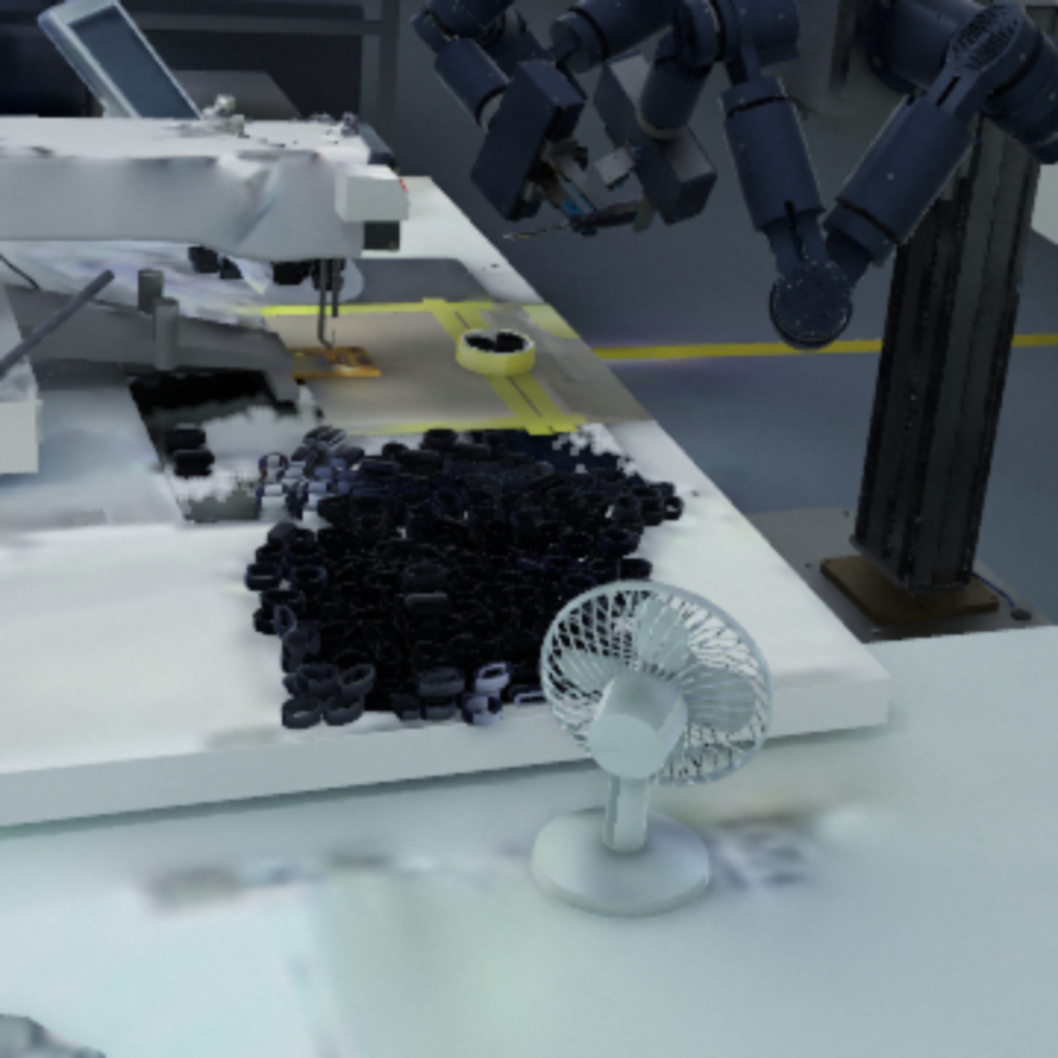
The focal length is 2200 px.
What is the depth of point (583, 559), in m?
2.046
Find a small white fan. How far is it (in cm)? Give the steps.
Location: (656, 877)
Opposite edges: (647, 916), (662, 582)
Apparent size = sqrt((662 - 647)**2 + (916 - 582)**2) = 334 px
True size ~ 25.1 cm
Distance from the camera = focal length * true size / apparent size = 2200 * 25.1 / 334 = 165.3 cm
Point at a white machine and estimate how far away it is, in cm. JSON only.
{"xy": [257, 174], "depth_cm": 221.0}
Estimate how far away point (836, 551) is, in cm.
302.4
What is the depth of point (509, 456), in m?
2.203
